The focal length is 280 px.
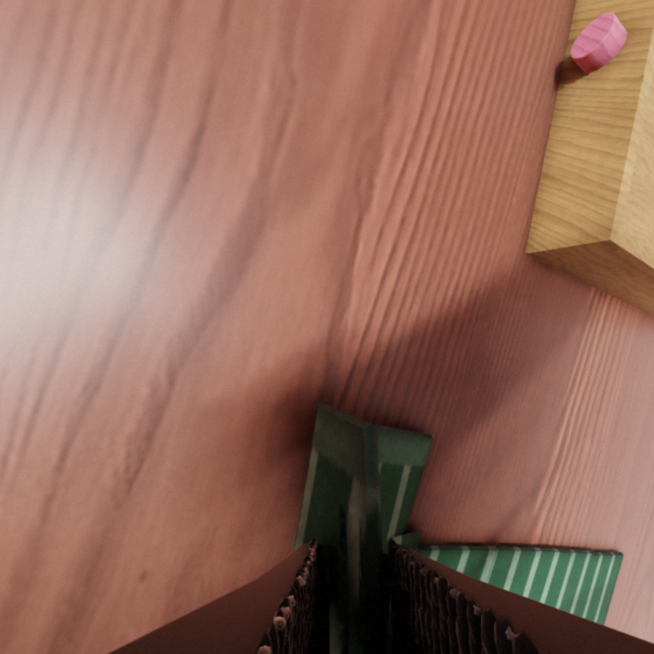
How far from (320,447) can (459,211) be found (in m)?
0.135

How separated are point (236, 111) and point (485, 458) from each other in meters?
0.214

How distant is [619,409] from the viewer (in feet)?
0.769

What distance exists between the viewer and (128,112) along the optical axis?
0.089m

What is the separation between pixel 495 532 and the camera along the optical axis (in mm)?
176

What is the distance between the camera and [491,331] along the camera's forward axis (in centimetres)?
16.2

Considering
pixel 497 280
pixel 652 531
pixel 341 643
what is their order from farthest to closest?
1. pixel 652 531
2. pixel 497 280
3. pixel 341 643

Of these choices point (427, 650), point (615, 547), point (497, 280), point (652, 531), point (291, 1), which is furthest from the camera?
point (652, 531)

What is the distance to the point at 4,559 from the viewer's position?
0.082m

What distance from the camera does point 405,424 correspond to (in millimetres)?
140

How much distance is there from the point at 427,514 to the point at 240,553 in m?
0.101

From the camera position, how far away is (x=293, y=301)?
0.371ft

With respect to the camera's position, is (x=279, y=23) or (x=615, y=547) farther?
(x=615, y=547)

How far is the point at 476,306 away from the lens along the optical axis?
0.156 meters

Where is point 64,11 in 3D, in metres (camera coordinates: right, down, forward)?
(-0.073, -0.087, 0.082)

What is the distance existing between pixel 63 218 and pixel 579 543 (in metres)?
0.383

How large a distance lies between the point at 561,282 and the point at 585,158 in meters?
0.074

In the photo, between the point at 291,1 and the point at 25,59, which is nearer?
the point at 25,59

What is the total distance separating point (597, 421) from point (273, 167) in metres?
0.297

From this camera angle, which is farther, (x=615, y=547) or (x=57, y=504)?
(x=615, y=547)

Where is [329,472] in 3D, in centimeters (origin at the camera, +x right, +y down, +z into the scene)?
(0.1, 4.1, 7.7)

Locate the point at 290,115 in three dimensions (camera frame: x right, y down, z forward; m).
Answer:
(-0.013, -0.079, 0.109)

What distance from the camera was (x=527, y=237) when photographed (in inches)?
6.69
